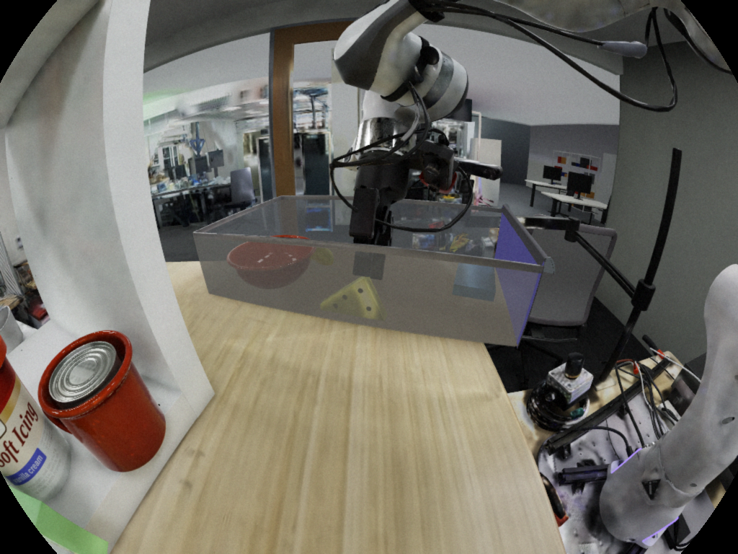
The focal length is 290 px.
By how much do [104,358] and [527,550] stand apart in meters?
0.335

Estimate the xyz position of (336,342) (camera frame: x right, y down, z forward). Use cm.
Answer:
(-4.0, 8.1, 34.9)

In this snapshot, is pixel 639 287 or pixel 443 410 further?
pixel 639 287

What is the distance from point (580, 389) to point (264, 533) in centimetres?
55.8

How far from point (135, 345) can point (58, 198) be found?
0.529 ft

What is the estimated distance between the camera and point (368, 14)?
0.225 metres

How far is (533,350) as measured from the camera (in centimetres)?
177.8

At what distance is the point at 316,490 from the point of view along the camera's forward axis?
7.00 inches

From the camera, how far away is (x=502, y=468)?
18.7 cm

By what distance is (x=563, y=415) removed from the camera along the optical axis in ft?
1.515

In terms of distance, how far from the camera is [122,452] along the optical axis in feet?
0.391

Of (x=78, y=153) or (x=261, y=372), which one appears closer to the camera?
(x=78, y=153)

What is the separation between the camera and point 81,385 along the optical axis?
111mm

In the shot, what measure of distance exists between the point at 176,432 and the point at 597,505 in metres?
0.613

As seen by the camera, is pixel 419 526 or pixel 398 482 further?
pixel 398 482

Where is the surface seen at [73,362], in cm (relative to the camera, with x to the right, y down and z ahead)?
(-22.1, 6.4, 12.6)

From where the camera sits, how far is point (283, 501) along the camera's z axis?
0.545ft
